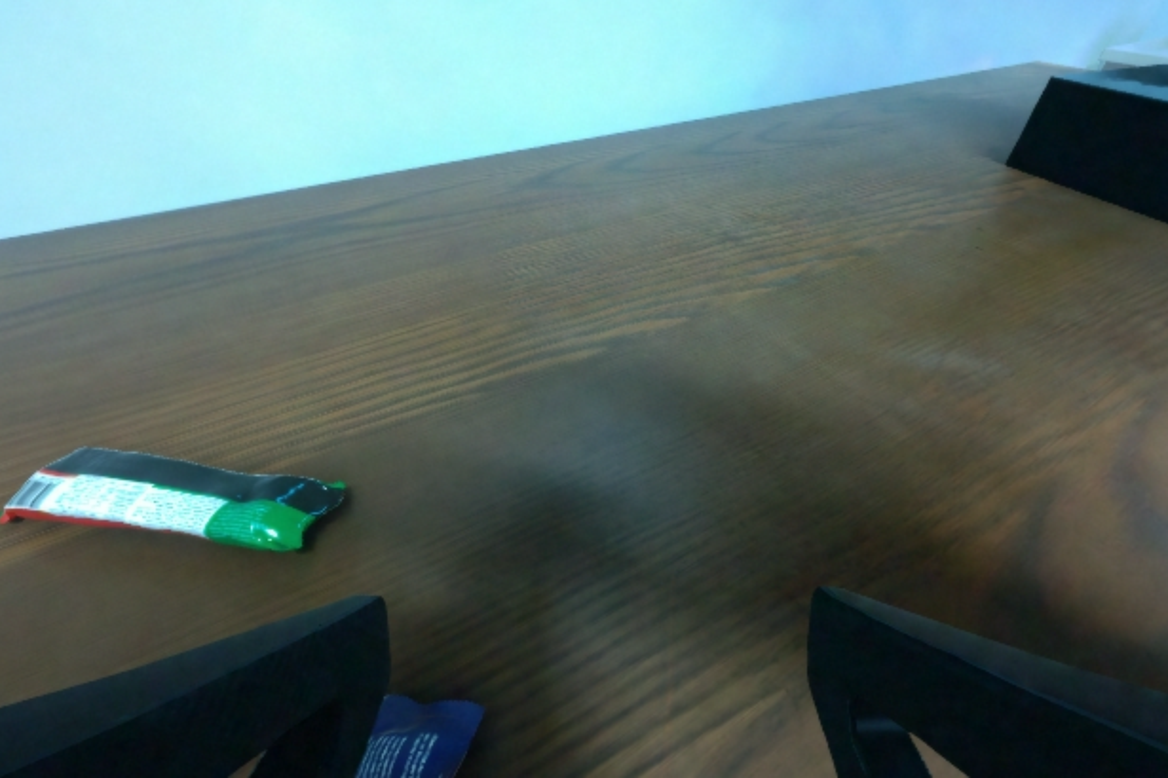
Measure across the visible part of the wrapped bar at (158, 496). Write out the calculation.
True span ≈ 12.0 cm
Opposite edges: (24, 483), (324, 514)
Span in the image = √((324 − 24)² + (514 − 483)²) = 302 px
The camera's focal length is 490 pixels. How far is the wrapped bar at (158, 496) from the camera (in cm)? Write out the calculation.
Distance = focal length × true span / span in the image = 490 × 12.0 / 302 = 19.5 cm
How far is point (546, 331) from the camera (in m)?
0.303
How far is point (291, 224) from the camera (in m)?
0.408
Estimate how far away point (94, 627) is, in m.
0.173
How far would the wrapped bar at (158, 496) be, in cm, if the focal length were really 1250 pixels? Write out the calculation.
Distance = focal length × true span / span in the image = 1250 × 12.0 / 302 = 49.7 cm
